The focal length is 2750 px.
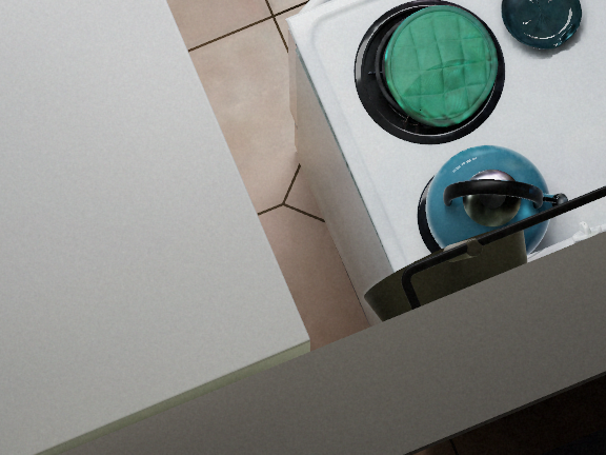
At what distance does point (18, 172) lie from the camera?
3674 mm

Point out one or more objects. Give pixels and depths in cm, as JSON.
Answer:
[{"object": "green cloth", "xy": [440, 54], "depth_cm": 449.2}]

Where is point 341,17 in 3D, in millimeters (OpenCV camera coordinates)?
(63, -346, 4530)

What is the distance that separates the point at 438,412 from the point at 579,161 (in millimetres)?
1411

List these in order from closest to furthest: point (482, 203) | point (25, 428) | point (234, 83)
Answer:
point (25, 428)
point (482, 203)
point (234, 83)

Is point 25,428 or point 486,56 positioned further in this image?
point 486,56

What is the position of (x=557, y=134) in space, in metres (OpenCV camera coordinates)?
(0.415, -0.152, 4.492)

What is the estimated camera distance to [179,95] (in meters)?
3.696

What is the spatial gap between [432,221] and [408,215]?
3.55 inches

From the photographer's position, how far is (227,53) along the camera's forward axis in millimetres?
5456

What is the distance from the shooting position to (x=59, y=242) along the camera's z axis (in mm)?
3655

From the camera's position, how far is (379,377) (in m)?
3.148

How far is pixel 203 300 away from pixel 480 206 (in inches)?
32.28

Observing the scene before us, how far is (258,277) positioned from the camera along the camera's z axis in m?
3.646

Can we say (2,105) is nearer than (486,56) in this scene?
Yes

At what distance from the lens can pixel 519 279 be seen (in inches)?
124.81

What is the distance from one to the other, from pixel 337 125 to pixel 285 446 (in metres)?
1.420

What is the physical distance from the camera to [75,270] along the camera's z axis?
11.968 feet
